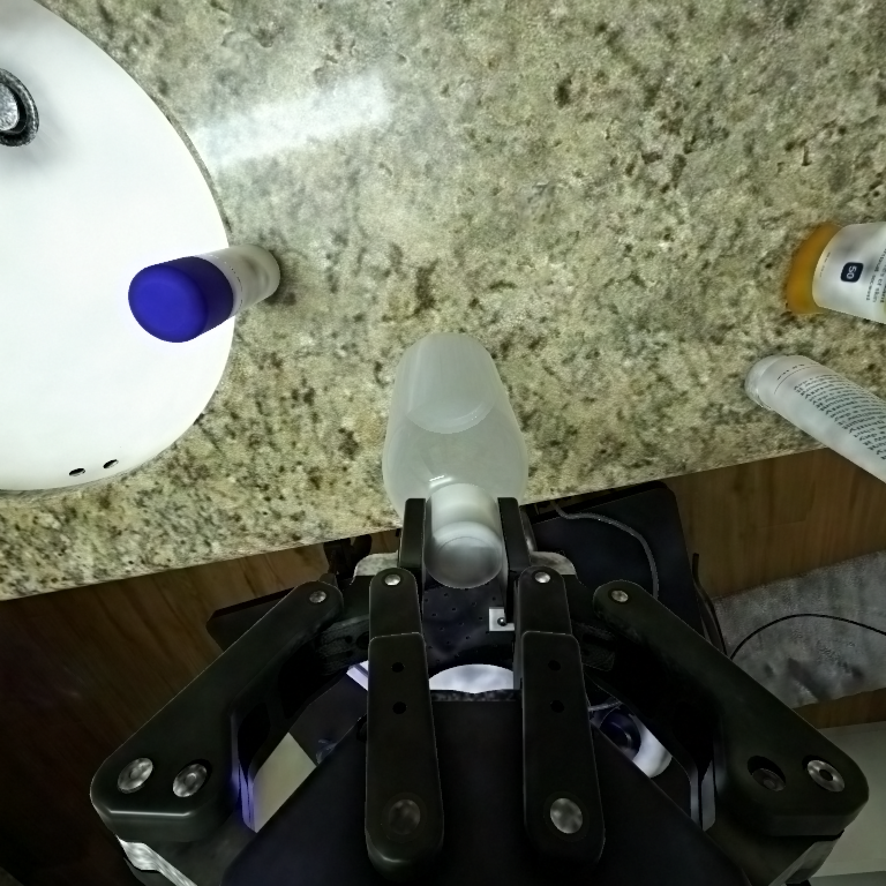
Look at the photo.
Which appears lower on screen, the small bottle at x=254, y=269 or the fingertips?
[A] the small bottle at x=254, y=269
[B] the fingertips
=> B
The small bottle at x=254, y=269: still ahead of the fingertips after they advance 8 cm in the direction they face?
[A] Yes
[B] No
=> A
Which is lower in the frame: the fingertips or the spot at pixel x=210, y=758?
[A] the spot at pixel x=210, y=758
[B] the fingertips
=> A
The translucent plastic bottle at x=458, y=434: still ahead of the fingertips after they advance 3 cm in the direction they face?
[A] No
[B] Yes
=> A
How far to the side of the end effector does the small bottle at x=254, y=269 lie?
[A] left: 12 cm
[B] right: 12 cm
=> A
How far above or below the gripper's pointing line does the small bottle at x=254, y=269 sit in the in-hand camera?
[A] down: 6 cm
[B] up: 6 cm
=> B
